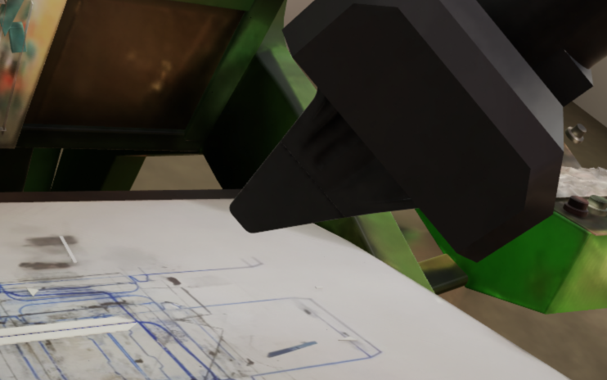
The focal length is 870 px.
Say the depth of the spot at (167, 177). approx. 2.190 metres
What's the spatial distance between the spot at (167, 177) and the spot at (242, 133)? approx. 1.207 metres
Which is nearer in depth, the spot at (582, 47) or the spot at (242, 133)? the spot at (582, 47)
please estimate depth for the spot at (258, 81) approx. 0.993 metres
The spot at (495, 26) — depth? approx. 0.192 metres
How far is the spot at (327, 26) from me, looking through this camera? approx. 0.164 metres
